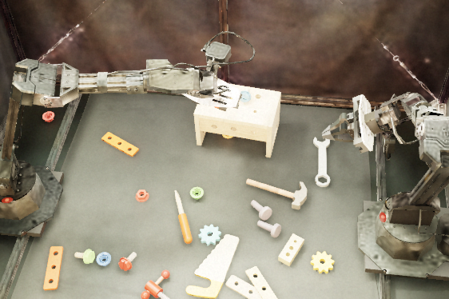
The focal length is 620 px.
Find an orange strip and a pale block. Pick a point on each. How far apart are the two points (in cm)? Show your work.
Orange strip: at (50, 272), depth ≈ 143.4 cm
Pale block: at (291, 252), depth ≈ 143.8 cm
Difference across the image ≈ 55.9 cm
Depth difference = 143.8 - 143.4 = 0.4 cm
Straight-line distance = sqrt(difference across the image^2 + depth difference^2) = sqrt(55.9^2 + 0.4^2) = 55.9 cm
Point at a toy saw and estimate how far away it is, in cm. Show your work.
Position in the image: (218, 261)
Edge pixels: (203, 261), (226, 272)
Apparent size = sqrt((226 - 203)^2 + (272 - 261)^2) = 25 px
Actual size ≈ 6.1 cm
Distance from the camera = focal length * actual size / apparent size = 620 * 6.1 / 25 = 151.3 cm
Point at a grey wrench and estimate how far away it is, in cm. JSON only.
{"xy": [323, 162], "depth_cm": 162.3}
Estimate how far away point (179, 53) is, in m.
1.723
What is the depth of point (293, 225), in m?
1.507
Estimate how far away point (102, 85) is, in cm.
127.1
